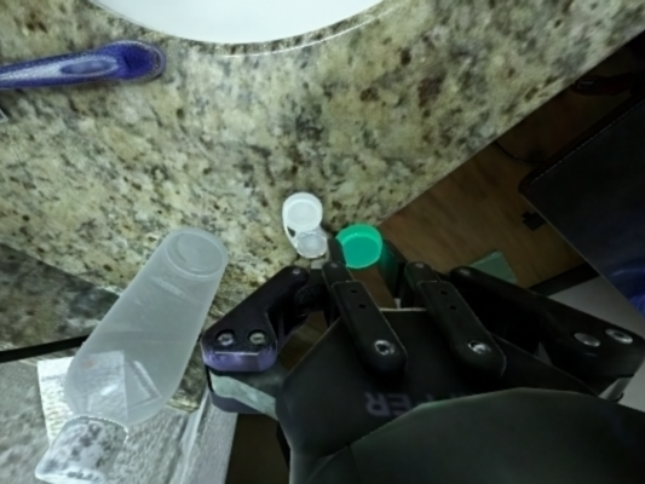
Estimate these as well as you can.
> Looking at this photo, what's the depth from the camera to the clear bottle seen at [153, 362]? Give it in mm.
127 millimeters
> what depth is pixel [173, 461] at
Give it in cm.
23.6 centimeters
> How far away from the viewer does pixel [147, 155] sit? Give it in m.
0.173 meters
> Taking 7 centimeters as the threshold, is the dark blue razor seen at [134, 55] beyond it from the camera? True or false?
true
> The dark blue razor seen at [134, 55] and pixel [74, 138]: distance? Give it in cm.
8.3 centimeters
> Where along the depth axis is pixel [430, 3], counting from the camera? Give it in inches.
5.5 inches
